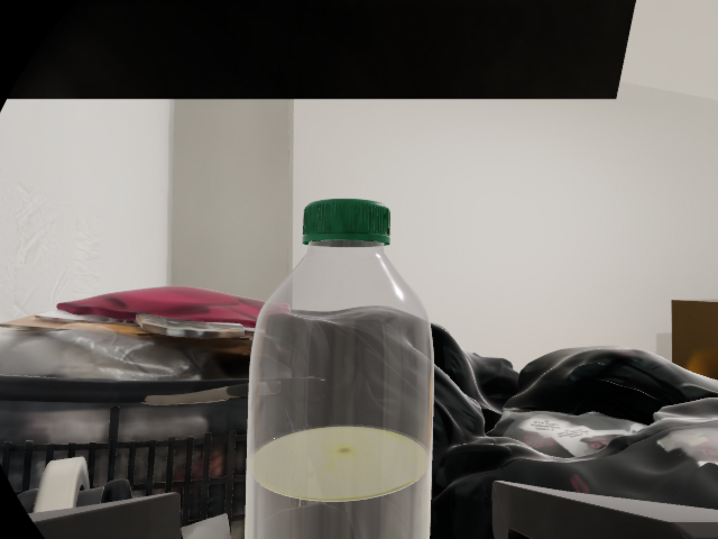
I need to know if the maroon cloth seen at (200, 300) is closer than 600mm to the camera. True or false?

True.

Next: depth of the spot at pixel (684, 380) minus depth of the dark grey plastic basket seen at (218, 524). Answer in mm.

127

How far into the scene is the clear bottle seen at (368, 321), counting from the camera, in mm?

171

Looking at this photo, is the spot at pixel (222, 273) farther from the camera than the spot at pixel (439, 408)? True or false?

True.

Tell me the distance from the camera to the spot at pixel (189, 244). Answer in mm.

1655

